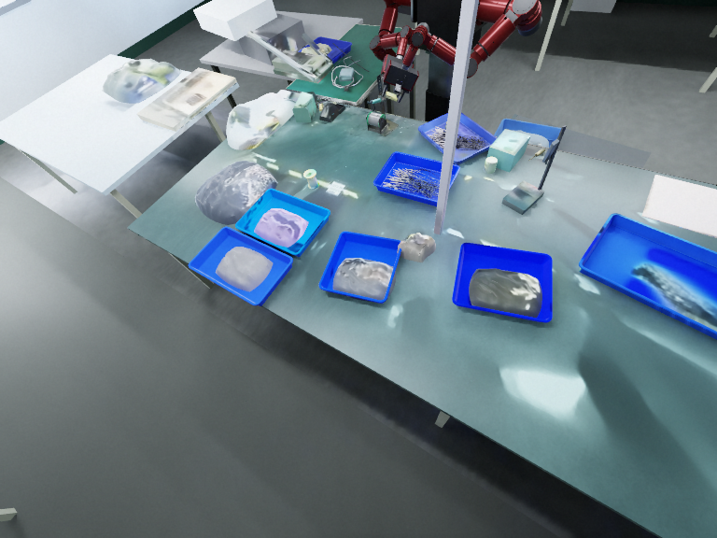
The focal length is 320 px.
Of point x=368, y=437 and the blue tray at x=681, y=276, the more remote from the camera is point x=368, y=437.
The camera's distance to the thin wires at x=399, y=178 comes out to 5.3 ft.
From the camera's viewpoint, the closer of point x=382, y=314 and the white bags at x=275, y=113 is point x=382, y=314.
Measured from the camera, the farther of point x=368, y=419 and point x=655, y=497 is point x=368, y=419.
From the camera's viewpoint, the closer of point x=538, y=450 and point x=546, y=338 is point x=538, y=450.
